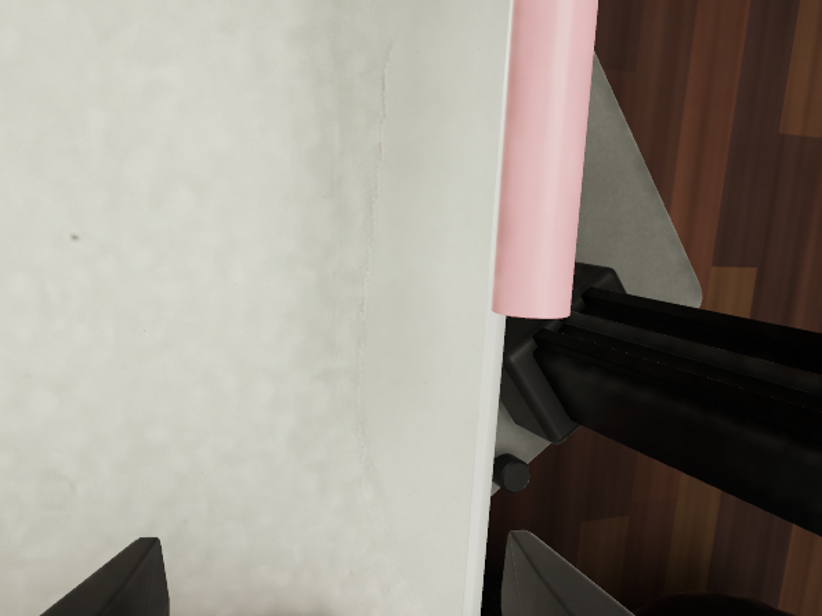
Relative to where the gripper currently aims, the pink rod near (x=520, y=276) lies 3.8 centimeters right and 1.9 centimeters up.
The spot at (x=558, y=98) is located 10.0 centimeters from the end effector's fingertips.
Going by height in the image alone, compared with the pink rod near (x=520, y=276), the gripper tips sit lower.
